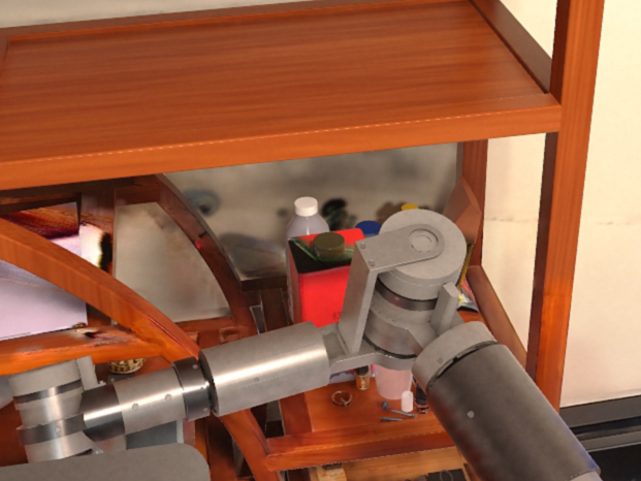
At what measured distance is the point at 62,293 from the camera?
1.122 m

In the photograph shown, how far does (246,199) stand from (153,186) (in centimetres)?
15.3

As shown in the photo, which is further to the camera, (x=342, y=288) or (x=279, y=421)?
(x=279, y=421)

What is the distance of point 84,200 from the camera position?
1301 millimetres

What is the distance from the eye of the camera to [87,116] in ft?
3.364

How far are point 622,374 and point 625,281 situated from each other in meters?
0.189

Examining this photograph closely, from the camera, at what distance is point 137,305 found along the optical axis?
3.443 feet

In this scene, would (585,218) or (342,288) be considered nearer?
(342,288)

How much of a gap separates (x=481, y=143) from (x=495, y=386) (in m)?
0.605

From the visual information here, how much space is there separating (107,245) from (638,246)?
0.811 meters

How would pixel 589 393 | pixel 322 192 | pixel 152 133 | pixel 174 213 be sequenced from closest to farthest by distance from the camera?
pixel 152 133
pixel 174 213
pixel 322 192
pixel 589 393

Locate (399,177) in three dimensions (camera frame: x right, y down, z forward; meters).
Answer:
(0.111, -0.088, 1.451)

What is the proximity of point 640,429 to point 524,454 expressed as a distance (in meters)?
0.943

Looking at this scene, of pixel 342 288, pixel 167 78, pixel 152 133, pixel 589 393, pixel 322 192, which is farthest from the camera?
pixel 589 393

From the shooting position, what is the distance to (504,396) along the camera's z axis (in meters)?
0.814

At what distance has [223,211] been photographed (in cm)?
144.1

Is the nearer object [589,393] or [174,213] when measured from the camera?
[174,213]

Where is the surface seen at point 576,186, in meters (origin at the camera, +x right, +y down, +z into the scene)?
(0.256, -0.054, 1.044)

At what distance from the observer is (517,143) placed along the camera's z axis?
4.752 ft

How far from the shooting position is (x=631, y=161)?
1.490 m

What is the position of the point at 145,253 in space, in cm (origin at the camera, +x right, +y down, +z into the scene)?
(-24.5, 1.8, 146.0)

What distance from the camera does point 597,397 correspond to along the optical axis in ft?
5.673

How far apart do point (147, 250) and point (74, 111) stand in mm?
446
